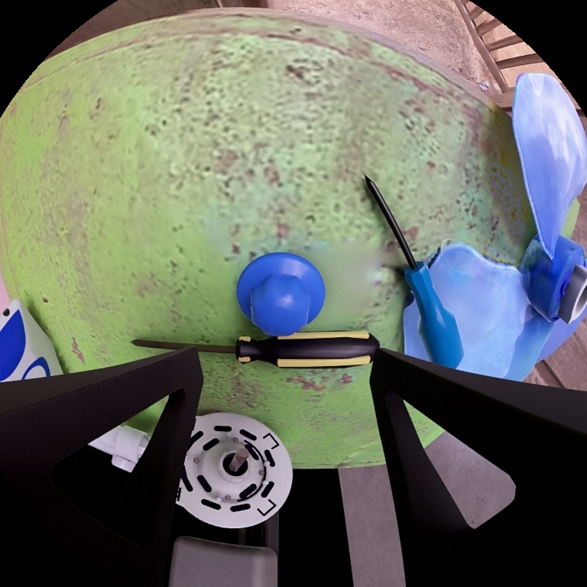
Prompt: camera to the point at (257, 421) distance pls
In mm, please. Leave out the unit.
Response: 218

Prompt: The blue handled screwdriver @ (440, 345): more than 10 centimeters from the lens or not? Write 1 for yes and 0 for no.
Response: 1

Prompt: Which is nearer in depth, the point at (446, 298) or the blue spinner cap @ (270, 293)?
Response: blue spinner cap @ (270, 293)

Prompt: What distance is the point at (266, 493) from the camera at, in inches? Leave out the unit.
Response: 6.5

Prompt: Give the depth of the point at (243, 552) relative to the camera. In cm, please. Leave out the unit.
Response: 19.2

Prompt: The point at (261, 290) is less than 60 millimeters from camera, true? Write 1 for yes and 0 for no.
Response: 0

